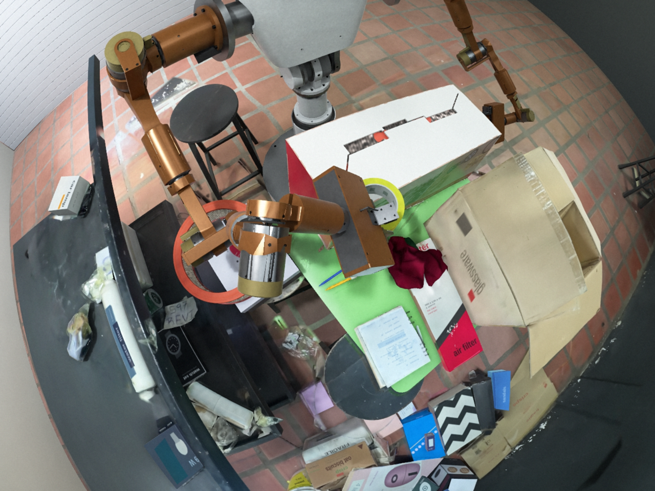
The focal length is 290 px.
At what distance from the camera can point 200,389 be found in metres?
0.81

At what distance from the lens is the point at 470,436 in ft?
4.11

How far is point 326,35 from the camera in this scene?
0.57 metres

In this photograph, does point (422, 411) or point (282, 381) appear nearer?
point (282, 381)

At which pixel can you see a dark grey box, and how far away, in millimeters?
[485,414], 1274 millimeters

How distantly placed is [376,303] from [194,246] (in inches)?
21.78

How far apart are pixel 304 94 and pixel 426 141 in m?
0.39

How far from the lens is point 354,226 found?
38.8 centimetres

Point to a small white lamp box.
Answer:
[72, 199]

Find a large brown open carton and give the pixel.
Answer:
(531, 268)

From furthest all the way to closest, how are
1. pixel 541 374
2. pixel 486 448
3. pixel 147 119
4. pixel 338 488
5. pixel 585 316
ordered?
pixel 541 374 → pixel 486 448 → pixel 338 488 → pixel 585 316 → pixel 147 119

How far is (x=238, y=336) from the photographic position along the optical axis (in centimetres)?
133.3

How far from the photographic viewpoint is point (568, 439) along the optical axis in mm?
1005

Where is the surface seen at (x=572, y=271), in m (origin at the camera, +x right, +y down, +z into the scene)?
(0.557, 0.059, 0.499)

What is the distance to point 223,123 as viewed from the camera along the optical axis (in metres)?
1.07

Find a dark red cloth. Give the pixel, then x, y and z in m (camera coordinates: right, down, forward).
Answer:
[414, 271], at (0.248, 0.074, 0.810)

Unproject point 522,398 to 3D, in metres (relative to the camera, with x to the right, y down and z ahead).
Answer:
(1.234, 0.968, 1.386)

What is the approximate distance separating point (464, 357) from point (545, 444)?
130.5 cm

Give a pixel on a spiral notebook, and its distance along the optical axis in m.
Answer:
(397, 359), 0.800 m

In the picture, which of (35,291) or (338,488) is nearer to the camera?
(35,291)

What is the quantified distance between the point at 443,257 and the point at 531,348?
0.39m

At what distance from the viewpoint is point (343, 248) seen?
0.40 metres
